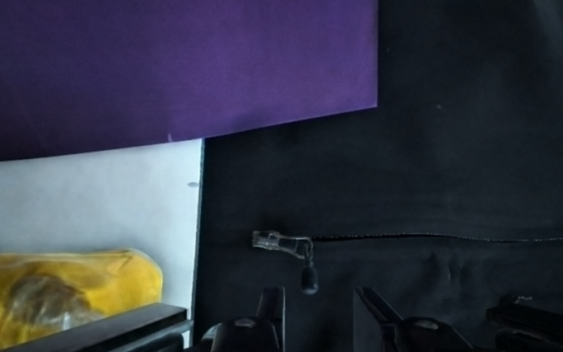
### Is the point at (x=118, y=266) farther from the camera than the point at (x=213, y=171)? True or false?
False

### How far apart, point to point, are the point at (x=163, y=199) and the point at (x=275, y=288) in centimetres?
7.4

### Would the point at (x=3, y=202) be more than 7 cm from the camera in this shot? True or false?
True

